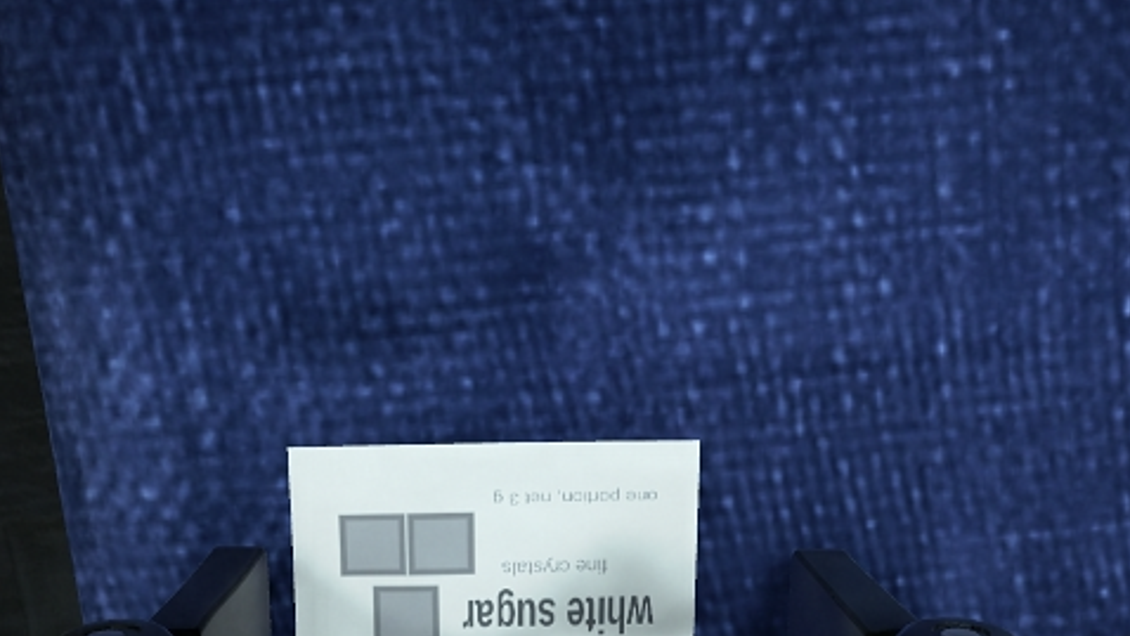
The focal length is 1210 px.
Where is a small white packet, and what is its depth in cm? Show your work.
Pixel: (395, 613)
Edge pixels: (293, 575), (694, 564)
Size in the image = √((694 − 293)² + (575 − 564)²) = 401 px
Actual size ≈ 5.7 cm
Distance from the camera = focal length × actual size / size in the image = 1210 × 5.7 / 401 = 17.2 cm
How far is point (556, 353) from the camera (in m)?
0.169
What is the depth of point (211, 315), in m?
0.166
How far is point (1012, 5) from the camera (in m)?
0.161
